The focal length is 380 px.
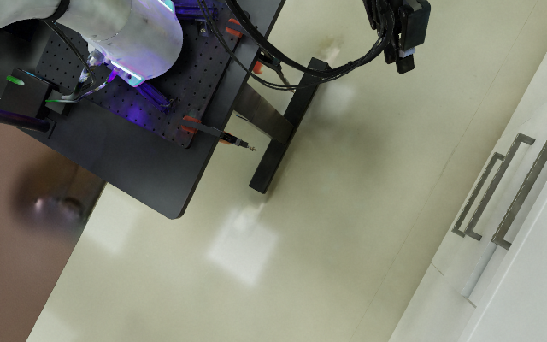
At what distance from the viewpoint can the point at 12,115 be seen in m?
0.795

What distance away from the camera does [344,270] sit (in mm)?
1394

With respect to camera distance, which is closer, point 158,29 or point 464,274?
point 158,29

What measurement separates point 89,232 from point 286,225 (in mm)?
920

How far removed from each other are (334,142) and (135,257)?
38.42 inches

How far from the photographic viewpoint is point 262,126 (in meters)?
1.161

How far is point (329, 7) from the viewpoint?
152.4cm

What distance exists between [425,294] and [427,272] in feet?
0.487

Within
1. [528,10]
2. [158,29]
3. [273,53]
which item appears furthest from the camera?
[528,10]

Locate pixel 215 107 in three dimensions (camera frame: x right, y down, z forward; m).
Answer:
(-0.117, -0.129, 0.773)

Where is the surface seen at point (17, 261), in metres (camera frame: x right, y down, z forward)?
(-1.218, 0.429, 1.813)

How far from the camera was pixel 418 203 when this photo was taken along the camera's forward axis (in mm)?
1349

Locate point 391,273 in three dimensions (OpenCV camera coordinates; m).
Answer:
(0.416, 0.361, 1.348)

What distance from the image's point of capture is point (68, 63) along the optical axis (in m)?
0.874

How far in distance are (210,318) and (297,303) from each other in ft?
1.192

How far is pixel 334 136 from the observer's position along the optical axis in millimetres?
1459

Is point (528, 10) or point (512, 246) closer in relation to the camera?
point (512, 246)

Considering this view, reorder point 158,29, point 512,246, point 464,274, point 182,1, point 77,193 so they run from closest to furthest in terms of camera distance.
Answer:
1. point 512,246
2. point 158,29
3. point 464,274
4. point 182,1
5. point 77,193

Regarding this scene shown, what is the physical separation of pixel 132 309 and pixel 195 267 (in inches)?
13.45

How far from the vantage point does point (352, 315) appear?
1368 mm

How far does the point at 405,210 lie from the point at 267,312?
0.643 metres

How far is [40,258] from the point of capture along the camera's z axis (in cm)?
177.7

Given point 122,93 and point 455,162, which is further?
point 455,162
